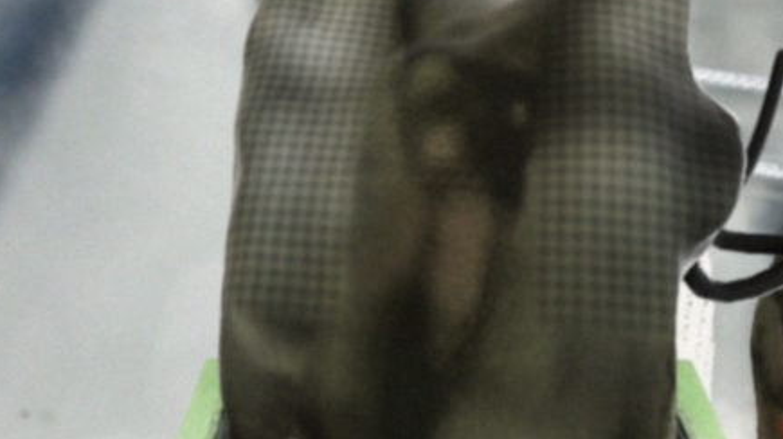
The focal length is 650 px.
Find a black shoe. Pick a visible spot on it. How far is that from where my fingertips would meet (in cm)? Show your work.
Where the fingertips would meet: pixel (443, 355), depth ~ 14.8 cm
Black shoe: pixel (479, 36), depth ~ 13.7 cm
Forward = object depth - fingertip depth = 13.7 - 14.8 = -1.1 cm
Right of the fingertips ~ 0.7 cm
Down from the fingertips ~ -7.0 cm
Distance = sqrt(forward**2 + right**2 + down**2) = sqrt((-1.1)**2 + 0.7**2 + (-7.0)**2) = 7.1 cm
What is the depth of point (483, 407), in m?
0.107
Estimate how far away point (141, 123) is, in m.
0.480
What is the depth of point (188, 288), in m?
0.422
